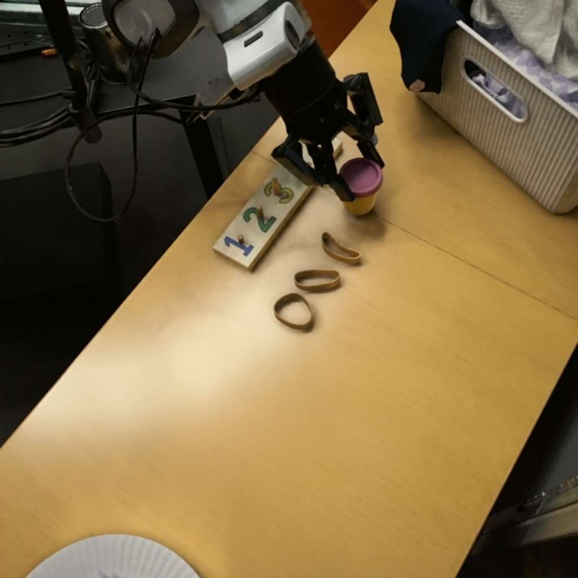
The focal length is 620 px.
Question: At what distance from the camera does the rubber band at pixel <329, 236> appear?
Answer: Close to 73.8 centimeters.

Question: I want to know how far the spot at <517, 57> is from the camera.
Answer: 72.5 centimeters, roughly.

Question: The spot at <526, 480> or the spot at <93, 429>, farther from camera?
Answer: The spot at <526, 480> is further.

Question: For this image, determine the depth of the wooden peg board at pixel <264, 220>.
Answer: Around 75.0 centimeters.

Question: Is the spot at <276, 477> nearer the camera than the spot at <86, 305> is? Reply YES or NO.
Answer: YES

